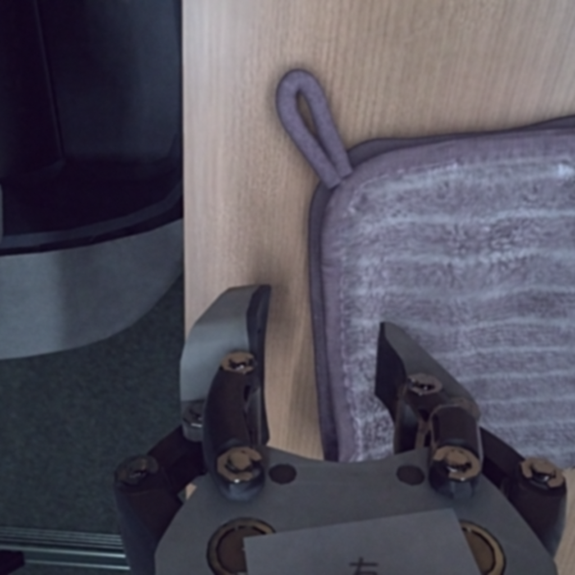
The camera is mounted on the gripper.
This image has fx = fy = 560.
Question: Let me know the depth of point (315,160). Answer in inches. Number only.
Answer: 6.8

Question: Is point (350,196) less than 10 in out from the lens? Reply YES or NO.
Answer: YES

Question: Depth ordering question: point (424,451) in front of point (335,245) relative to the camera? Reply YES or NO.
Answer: YES

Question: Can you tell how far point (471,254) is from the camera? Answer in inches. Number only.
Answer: 7.3

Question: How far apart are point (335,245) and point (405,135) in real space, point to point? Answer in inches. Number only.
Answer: 1.7

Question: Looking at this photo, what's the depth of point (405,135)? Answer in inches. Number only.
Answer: 7.2

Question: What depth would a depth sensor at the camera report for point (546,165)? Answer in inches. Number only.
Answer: 6.9

